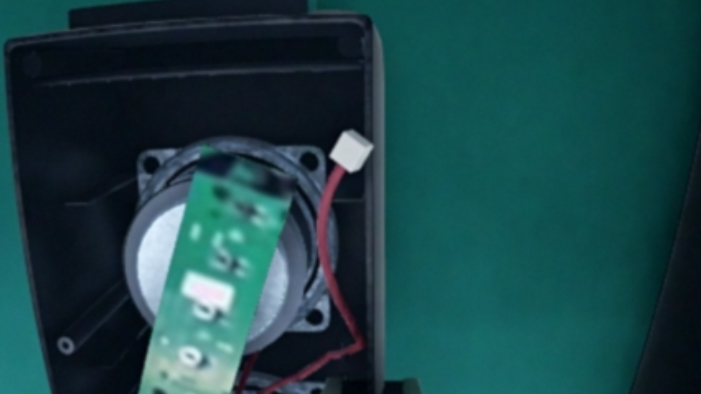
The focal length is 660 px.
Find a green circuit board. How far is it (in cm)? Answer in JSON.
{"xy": [230, 246], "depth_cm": 16.7}
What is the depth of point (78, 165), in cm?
17.6
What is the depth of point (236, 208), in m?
0.164
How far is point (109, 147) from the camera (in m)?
0.197
